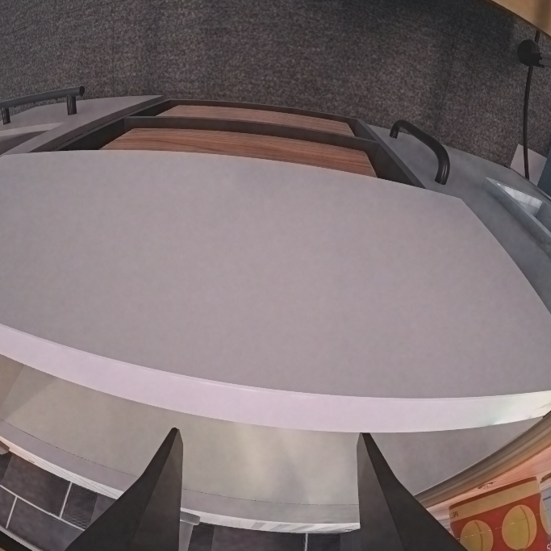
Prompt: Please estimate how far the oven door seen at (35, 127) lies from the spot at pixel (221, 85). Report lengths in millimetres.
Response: ~307 millimetres

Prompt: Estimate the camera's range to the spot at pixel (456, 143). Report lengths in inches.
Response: Roughly 18.5 inches from the viewpoint.

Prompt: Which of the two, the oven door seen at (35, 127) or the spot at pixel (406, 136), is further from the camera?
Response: Probably the spot at pixel (406, 136).

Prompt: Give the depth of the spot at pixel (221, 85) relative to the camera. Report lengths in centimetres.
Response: 45.0 centimetres.

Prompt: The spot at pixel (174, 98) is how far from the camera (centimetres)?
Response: It's roughly 46.6 centimetres from the lens.

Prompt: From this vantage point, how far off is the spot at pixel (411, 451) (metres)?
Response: Approximately 0.162 metres.

